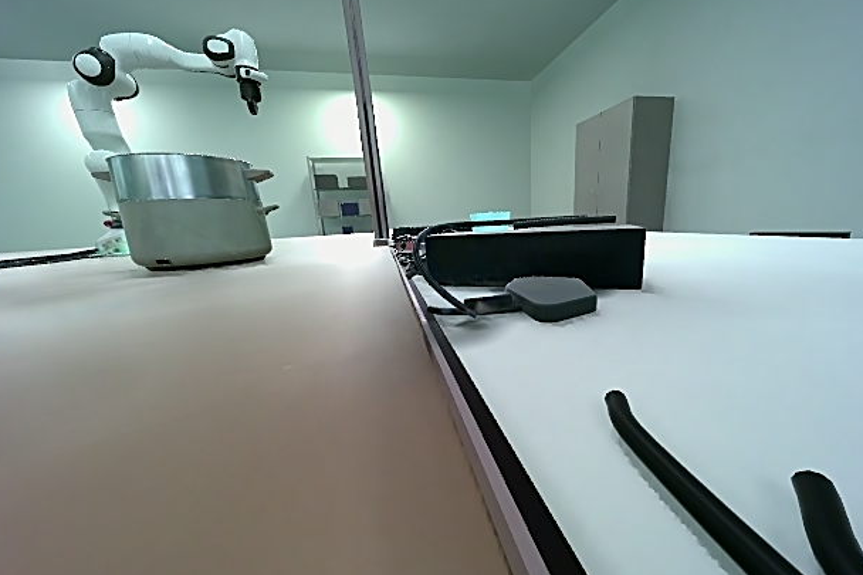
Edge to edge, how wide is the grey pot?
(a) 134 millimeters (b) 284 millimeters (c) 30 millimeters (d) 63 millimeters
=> (a) 134 millimeters
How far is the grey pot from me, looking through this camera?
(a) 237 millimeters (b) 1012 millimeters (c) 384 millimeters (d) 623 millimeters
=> (d) 623 millimeters
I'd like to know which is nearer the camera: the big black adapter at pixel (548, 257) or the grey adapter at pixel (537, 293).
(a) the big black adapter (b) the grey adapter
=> (b) the grey adapter
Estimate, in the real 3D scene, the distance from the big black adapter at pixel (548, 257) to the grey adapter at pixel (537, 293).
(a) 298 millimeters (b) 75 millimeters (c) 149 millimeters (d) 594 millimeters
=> (b) 75 millimeters
